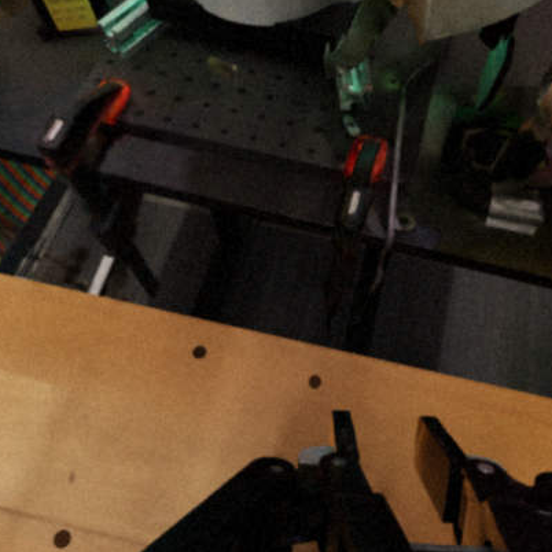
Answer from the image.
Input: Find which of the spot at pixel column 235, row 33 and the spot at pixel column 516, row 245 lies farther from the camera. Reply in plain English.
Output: I think the spot at pixel column 235, row 33.
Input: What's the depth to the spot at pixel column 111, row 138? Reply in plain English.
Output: Maybe 16.0 inches.
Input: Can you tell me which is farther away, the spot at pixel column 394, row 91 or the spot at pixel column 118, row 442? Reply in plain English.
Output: I think the spot at pixel column 394, row 91.
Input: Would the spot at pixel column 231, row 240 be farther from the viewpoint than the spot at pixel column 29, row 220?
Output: No.
